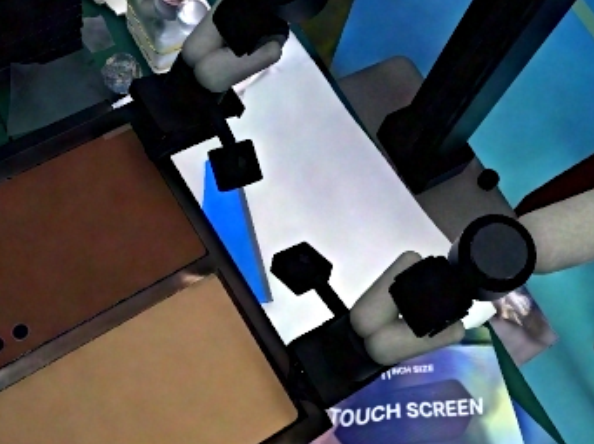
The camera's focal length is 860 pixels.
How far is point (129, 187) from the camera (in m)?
0.894
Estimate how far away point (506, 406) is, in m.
1.012
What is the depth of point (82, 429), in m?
0.793
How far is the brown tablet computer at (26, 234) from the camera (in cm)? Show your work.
Physical size ≈ 16.9 cm
Endpoints: (1, 183), (74, 328)
Size in pixels = √((74 - 1)² + (328 - 183)²) = 162 px
Distance = focal length × physical size / size in pixels = 860 × 16.9 / 162 = 89.7 cm
